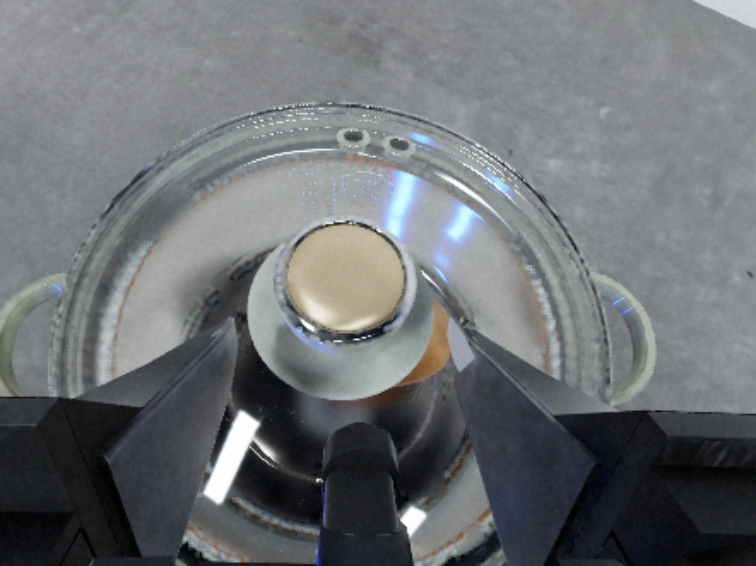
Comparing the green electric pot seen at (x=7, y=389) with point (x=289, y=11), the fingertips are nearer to the green electric pot seen at (x=7, y=389).
